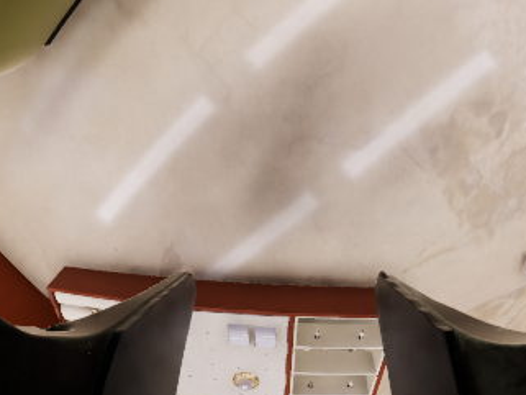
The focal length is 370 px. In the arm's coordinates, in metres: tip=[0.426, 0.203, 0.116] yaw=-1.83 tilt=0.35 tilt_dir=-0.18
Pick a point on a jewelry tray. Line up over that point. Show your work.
Jewelry tray: pixel (338, 304)
Where the gripper would land: (288, 211)
Offset right in the image ≈ 0.027 m
Offset up in the image ≈ -0.047 m
Image right, in the arm's axes = (cos(yaw), sin(yaw)) = (cos(-1.83), sin(-1.83)) = (-0.256, -0.967)
Image up, in the arm's axes = (-sin(yaw), cos(yaw)) = (0.967, -0.256)
Move = offset right × image right + offset up × image up = 0.027 × (-0.256, -0.967) + (-0.047) × (0.967, -0.256) = (-0.052, -0.014) m
New position = tip + move = (0.426, 0.203) + (-0.052, -0.014) = (0.374, 0.189) m
Length of the move = √((-0.052)² + (-0.014)²) = 0.054 m
Lined up already (within 0.02 m)? 0.054 ≥ 0.02, so no
